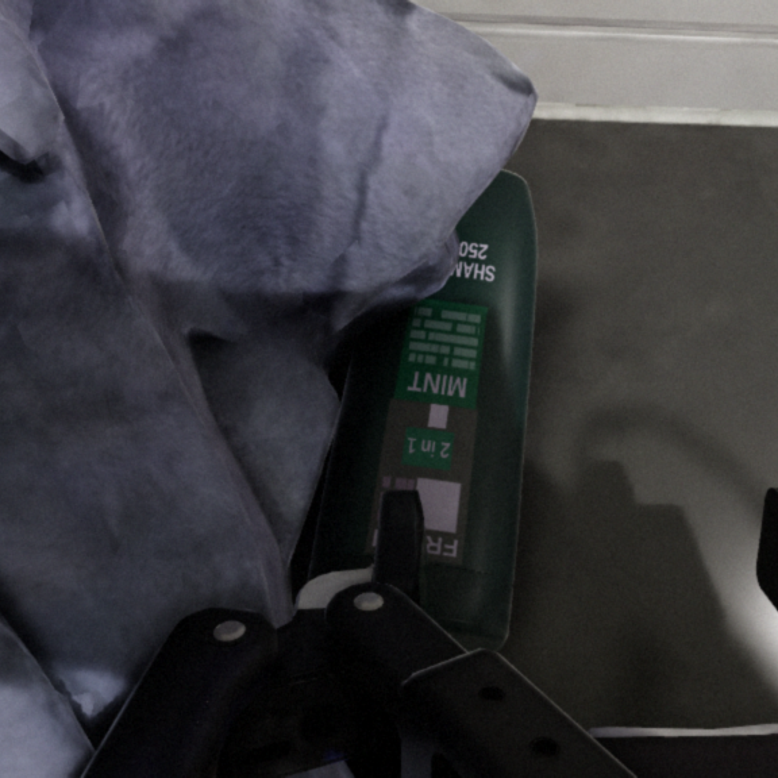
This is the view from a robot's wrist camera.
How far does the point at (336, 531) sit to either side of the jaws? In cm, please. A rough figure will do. Left: 5 centimeters.
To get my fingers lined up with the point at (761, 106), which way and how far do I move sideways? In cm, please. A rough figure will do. Right: 9 centimeters.
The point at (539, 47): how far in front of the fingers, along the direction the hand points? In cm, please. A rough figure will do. 14 centimeters.
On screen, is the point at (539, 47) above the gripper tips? Yep.
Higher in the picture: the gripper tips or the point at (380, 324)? The point at (380, 324).
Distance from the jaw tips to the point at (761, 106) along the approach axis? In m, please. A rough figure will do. 0.15 meters.
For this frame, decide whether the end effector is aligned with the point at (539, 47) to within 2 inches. Nope.
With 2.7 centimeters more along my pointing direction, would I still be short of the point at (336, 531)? Nope.
